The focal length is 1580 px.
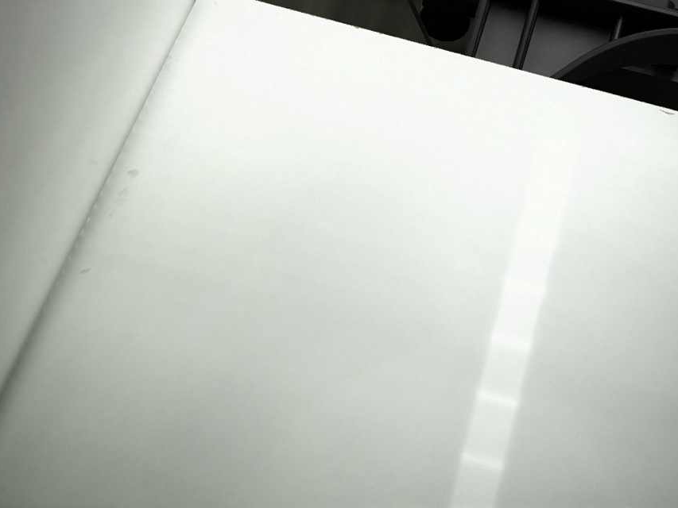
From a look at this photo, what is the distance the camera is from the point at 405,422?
20.00 inches

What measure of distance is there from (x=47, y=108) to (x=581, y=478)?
20.2cm

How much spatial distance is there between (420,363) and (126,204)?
11.9 centimetres

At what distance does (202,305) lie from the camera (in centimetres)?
52.9

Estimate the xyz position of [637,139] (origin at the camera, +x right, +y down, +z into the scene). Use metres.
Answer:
(0.114, -0.044, 0.607)

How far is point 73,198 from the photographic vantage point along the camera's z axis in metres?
0.521

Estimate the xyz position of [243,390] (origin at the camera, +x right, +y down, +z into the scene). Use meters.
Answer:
(-0.031, 0.044, 0.509)

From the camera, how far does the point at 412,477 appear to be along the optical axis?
0.495 metres

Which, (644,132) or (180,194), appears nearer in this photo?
(180,194)

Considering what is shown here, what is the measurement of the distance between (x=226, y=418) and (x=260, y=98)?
0.483 ft

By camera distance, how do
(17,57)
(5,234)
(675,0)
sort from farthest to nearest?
1. (675,0)
2. (5,234)
3. (17,57)

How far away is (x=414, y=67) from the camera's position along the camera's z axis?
619mm

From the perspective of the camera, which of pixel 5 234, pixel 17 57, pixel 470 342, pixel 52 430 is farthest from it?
pixel 470 342

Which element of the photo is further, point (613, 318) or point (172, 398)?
point (613, 318)

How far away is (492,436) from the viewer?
50.9 cm

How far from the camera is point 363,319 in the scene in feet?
1.750

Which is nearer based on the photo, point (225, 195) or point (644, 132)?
point (225, 195)

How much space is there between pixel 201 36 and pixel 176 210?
92mm

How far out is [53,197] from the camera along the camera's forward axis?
1.629 ft

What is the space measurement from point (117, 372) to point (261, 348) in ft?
0.158

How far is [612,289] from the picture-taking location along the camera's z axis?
1.824 ft

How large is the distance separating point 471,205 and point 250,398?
4.74 inches

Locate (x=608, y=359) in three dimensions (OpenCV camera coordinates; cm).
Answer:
(9.1, 3.6, 53.5)
